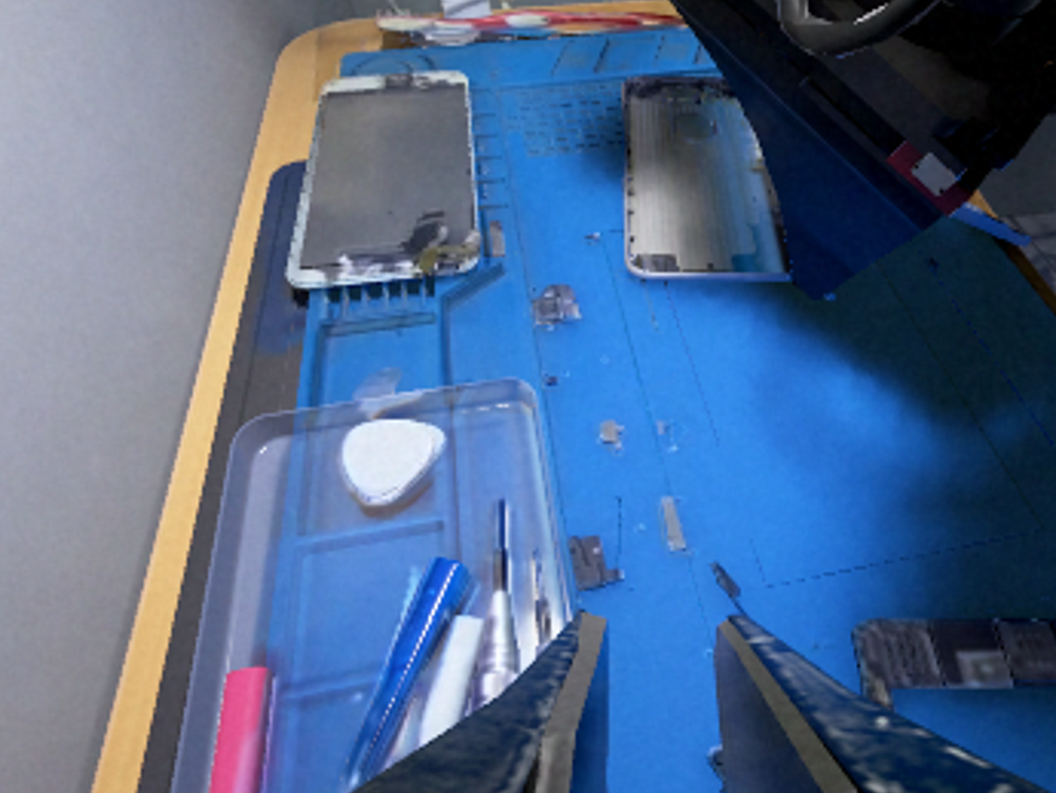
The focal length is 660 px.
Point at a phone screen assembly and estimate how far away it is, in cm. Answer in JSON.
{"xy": [414, 154], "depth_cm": 30.7}
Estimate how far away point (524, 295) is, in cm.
27.0
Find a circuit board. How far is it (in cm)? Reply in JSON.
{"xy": [883, 659], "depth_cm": 18.7}
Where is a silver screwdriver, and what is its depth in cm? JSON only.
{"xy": [491, 659], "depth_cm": 16.6}
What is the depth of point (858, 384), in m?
0.25
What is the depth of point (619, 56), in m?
0.40
